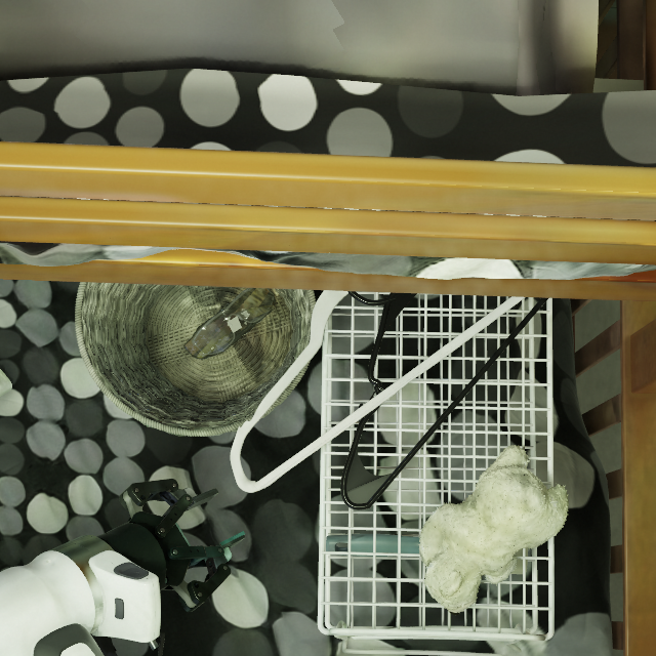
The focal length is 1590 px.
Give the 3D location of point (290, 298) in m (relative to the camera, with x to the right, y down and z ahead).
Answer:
(-0.048, -0.037, 2.030)

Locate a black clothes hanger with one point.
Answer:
(354,494)

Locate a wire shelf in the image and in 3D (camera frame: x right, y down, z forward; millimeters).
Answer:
[481, 636], at (162, 326, 1689)

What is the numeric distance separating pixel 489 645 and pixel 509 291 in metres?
0.742

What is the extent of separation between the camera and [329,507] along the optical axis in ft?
6.296

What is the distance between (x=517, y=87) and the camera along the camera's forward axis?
126.0 cm

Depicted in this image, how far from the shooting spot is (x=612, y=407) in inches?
85.02

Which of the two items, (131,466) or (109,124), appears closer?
(109,124)

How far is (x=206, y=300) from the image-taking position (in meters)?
2.102

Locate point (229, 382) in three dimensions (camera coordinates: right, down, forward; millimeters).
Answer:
(-130, 72, 2096)

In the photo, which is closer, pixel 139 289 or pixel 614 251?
pixel 614 251

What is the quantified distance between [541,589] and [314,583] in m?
0.289

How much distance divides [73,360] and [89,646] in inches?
27.99

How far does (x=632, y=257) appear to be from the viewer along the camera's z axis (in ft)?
4.253

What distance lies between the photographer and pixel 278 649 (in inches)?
79.73

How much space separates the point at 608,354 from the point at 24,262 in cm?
108.1

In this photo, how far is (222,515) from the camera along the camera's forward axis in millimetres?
2056

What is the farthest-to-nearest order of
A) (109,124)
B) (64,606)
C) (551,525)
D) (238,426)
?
(238,426) → (551,525) → (64,606) → (109,124)

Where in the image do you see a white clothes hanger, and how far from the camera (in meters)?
[327, 297], 1.758 meters

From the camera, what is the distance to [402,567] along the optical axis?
2043mm

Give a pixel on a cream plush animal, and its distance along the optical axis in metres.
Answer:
(516, 499), 1.647 metres
